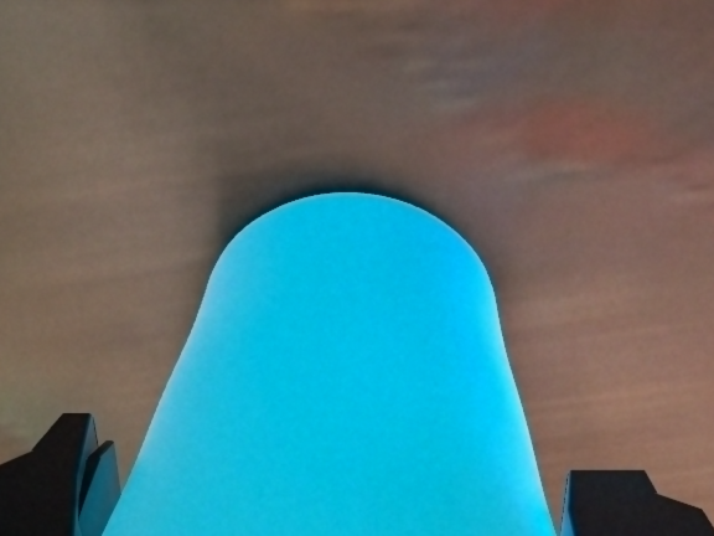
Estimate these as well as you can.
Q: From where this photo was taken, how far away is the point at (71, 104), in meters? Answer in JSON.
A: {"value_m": 0.108}
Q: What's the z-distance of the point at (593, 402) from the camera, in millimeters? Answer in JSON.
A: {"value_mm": 130}
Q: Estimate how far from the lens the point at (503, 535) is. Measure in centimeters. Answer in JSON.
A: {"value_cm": 7.4}
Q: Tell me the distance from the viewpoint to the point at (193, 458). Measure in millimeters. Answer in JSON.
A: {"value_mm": 79}
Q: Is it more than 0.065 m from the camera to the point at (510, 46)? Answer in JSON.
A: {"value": true}
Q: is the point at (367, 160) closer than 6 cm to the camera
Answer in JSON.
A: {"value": false}
